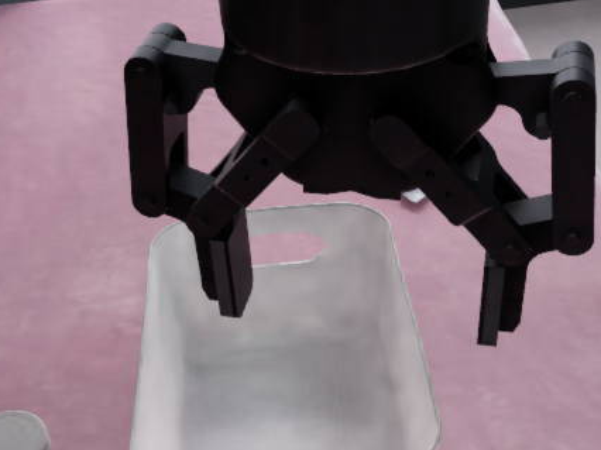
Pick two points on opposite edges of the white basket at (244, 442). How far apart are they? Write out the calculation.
Physical size ≈ 16.7 cm
Edges: (134, 409), (432, 385)
Apparent size = √((432 - 134)² + (409 - 385)²) = 299 px
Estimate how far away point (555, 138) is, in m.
0.255
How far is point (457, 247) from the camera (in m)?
0.753
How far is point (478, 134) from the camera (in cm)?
29.0
